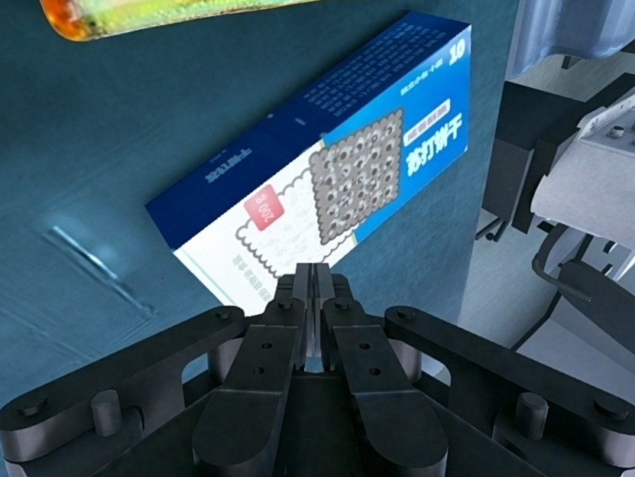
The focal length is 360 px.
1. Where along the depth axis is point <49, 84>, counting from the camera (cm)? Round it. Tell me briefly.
Looking through the camera, point <49, 84> is about 15cm away.
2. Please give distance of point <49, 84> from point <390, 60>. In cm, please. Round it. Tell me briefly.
The real-world distance between point <49, 84> and point <390, 60> is approximately 18cm.
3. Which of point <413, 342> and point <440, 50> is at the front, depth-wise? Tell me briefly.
Between point <413, 342> and point <440, 50>, the one more in the foreground is point <413, 342>.
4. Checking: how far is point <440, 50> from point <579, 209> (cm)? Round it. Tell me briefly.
The distance from point <440, 50> to point <579, 209> is 41cm.
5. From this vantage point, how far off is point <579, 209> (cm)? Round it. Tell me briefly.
From where the picture was taken, point <579, 209> is about 50cm away.
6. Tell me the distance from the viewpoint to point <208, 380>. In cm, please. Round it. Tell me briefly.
Looking through the camera, point <208, 380> is about 11cm away.
